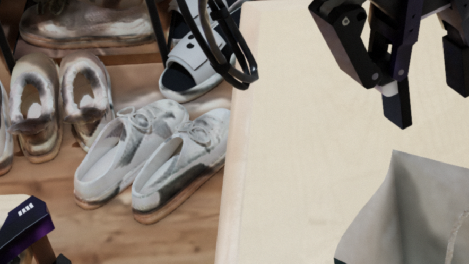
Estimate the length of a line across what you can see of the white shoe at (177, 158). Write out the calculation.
Real size: about 9.9 cm
Endpoints: (162, 142), (200, 184)
Size in pixels = sqrt((200 - 162)^2 + (184 - 142)^2) = 57 px
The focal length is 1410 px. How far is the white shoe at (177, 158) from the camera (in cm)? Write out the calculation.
Distance = focal length * real size / size in pixels = 1410 * 9.9 / 57 = 244.9 cm
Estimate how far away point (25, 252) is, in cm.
133.8
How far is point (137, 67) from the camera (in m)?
2.631
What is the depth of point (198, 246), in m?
2.321
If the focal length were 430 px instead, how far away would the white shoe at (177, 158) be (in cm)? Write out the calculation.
Distance = focal length * real size / size in pixels = 430 * 9.9 / 57 = 74.7 cm
